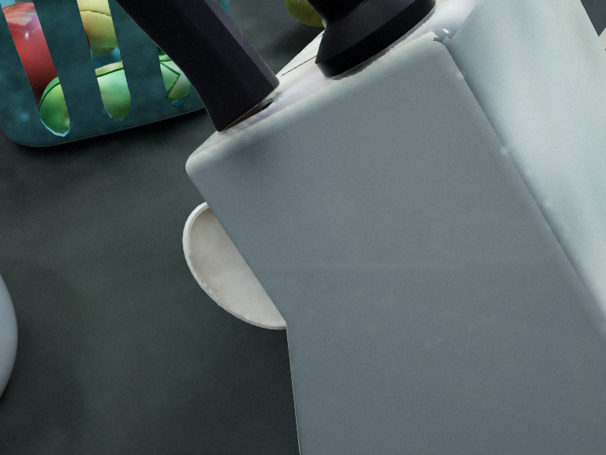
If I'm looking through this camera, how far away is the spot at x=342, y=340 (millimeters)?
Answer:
about 153 mm
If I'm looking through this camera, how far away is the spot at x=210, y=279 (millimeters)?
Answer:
about 166 mm
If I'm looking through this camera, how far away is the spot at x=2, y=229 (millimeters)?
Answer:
about 307 mm
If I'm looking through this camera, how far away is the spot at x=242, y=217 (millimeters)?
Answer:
about 144 mm
